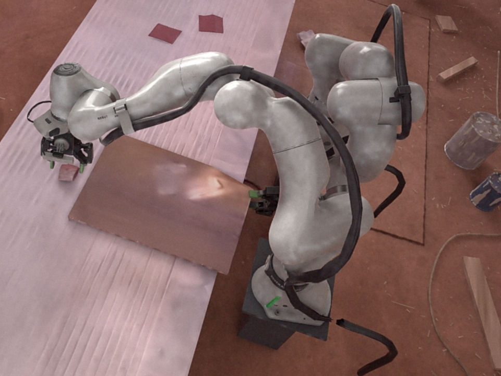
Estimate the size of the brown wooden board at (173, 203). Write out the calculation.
Actual size ≈ 48.4 cm
Opposite edges: (89, 174), (242, 228)
Size in pixels = √((242 - 89)² + (228 - 174)²) = 162 px
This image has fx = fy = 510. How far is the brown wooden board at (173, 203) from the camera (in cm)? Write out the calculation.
Depth = focal length · actual size / size in pixels = 510 · 48.4 / 162 = 152.4 cm
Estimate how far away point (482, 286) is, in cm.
188.7
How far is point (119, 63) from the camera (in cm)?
184.8
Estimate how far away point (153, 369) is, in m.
1.26
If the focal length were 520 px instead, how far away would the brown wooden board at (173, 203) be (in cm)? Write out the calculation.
Depth = focal length · actual size / size in pixels = 520 · 48.4 / 162 = 155.4 cm
